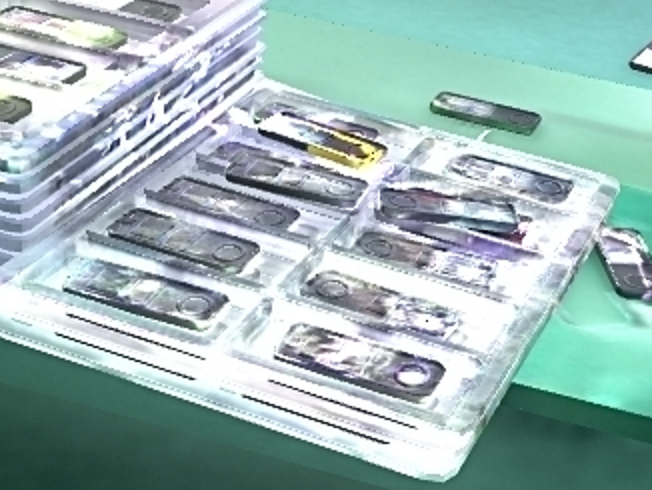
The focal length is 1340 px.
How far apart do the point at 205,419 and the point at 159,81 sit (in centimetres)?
108.5

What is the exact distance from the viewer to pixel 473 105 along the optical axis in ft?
4.595

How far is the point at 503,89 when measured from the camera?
1473 mm

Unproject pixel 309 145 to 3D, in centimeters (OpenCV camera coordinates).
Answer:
(-1.4, -8.5, 114.6)

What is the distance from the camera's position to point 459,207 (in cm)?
107.3

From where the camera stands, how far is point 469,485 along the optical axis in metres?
2.021

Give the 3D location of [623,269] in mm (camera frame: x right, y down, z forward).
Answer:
(249, 20, 1114)

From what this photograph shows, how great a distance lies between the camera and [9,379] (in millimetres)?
2164

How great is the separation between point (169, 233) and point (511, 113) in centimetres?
50.2

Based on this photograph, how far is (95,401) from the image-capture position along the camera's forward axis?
6.991ft

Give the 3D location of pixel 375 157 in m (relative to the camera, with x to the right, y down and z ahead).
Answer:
(0.042, -0.074, 1.137)

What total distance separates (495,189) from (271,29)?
50.9 centimetres

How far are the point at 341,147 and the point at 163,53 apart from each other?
16.7 centimetres

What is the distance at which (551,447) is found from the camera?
2.124m

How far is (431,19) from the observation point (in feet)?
5.436

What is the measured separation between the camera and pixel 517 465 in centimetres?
207.5

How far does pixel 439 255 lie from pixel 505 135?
367 millimetres

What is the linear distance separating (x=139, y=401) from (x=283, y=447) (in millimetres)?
250
